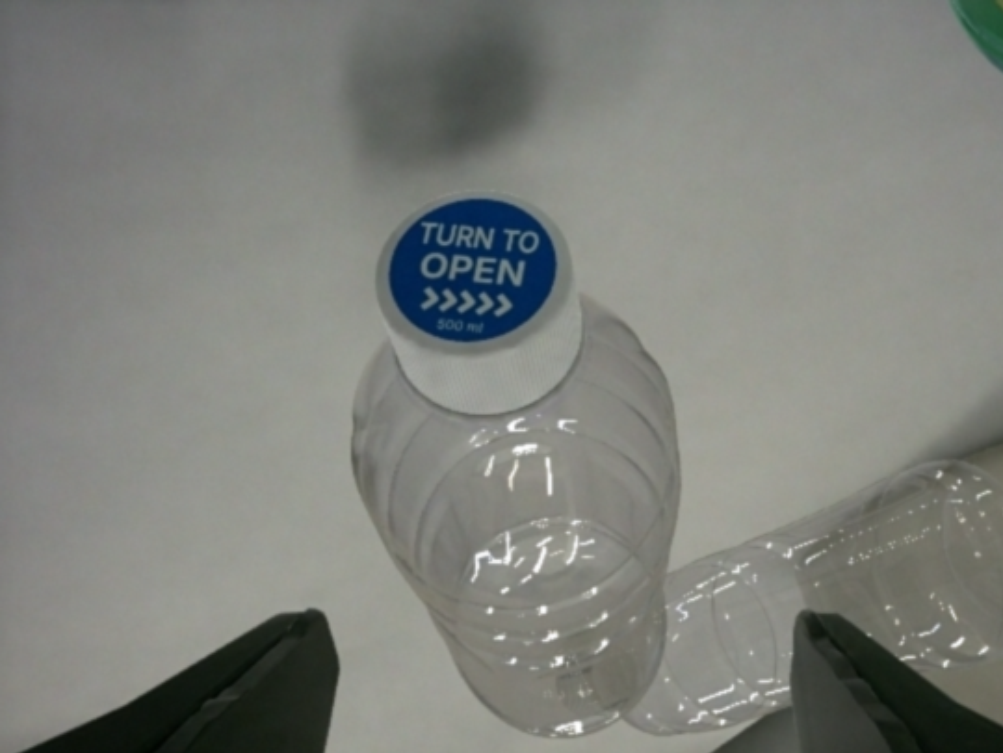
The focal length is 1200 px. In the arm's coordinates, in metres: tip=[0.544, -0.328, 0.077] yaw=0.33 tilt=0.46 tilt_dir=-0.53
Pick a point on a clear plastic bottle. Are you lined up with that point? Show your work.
Clear plastic bottle: pixel (554, 528)
Going straight down, the gripper lands at: (378, 59)
Error right in the picture: about 0.005 m
Error up in the picture: about -0.054 m
Picture right, in the arm's axes = (cos(yaw), sin(yaw)) = (cos(0.33), sin(0.33)) = (0.946, 0.324)
Picture up, in the arm's axes = (-sin(yaw), cos(yaw)) = (-0.324, 0.946)
Move = error right * picture right + error up * picture up = 0.005 * (0.946, 0.324) + (-0.054) * (-0.324, 0.946) = (0.022, -0.049) m
Goal = tip + move = (0.544, -0.328) + (0.022, -0.049) = (0.566, -0.377) m
Length of the move = sqrt(0.022^2 + (-0.049)^2) = 0.054 m
Lined up (within 0.02 m)? 0.054 >= 0.02, so no
